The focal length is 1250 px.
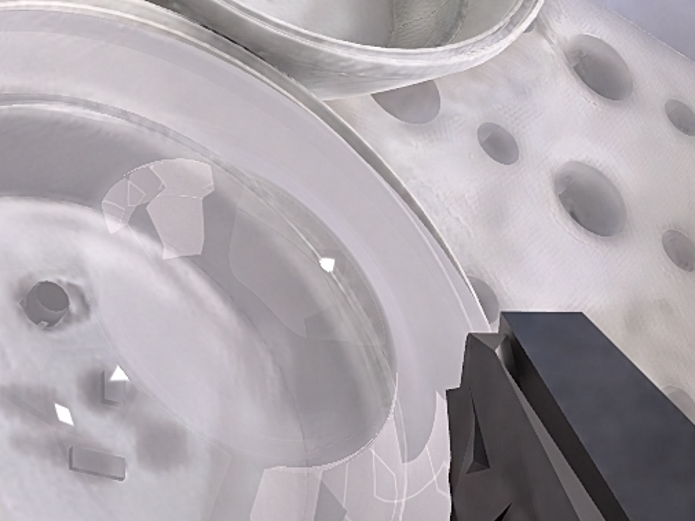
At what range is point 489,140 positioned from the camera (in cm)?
39.4

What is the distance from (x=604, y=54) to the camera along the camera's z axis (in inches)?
17.60

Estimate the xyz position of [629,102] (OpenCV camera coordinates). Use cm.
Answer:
(9.2, -5.2, 43.3)

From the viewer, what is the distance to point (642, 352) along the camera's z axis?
36.9cm

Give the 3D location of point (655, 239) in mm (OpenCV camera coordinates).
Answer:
(94, -6, 401)

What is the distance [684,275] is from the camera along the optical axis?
1.310 ft

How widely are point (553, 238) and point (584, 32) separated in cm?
9.8

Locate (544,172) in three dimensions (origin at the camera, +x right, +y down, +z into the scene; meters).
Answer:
(0.058, -0.026, 0.388)

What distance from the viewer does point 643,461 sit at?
52 mm

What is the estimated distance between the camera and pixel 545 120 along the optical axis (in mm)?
403

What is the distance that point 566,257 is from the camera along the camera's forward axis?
0.373 meters

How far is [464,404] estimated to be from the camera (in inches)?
2.59

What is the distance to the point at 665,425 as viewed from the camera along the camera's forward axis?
0.056 meters
